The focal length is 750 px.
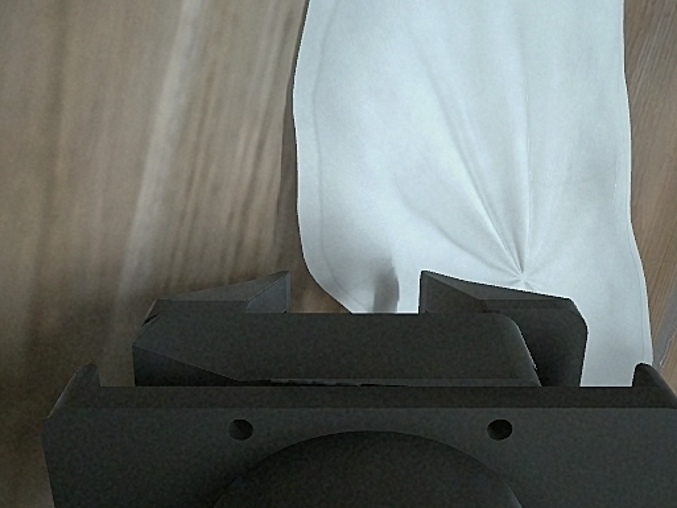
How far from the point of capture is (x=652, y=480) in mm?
120

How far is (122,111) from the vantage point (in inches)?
6.78

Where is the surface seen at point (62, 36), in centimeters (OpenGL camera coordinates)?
(-5.9, 4.6, -15.8)

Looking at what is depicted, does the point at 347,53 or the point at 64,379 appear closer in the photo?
the point at 64,379

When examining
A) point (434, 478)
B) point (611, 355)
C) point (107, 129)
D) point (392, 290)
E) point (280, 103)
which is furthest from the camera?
point (611, 355)

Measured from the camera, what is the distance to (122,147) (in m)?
0.175

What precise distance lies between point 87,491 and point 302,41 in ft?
0.410

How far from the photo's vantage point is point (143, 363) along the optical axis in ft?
0.433

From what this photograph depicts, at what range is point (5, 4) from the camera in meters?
0.149

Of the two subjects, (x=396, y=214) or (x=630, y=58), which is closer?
(x=396, y=214)

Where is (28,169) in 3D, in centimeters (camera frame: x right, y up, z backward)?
(-6.8, 1.8, -16.2)

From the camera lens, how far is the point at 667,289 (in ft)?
1.384

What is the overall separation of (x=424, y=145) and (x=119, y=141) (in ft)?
0.329

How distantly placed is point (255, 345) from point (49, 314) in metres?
0.069

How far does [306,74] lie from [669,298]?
0.311 meters

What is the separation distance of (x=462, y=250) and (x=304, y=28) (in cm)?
9.9

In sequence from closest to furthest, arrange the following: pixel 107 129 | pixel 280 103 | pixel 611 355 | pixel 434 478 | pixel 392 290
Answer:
pixel 434 478
pixel 107 129
pixel 280 103
pixel 392 290
pixel 611 355

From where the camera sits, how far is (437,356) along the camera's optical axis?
0.417 feet

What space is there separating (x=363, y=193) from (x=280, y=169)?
27 mm

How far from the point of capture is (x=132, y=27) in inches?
6.59

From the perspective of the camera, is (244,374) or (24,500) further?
(24,500)

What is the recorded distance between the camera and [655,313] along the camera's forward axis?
1.382 feet

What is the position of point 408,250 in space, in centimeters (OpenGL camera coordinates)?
(2.2, 0.1, -23.7)
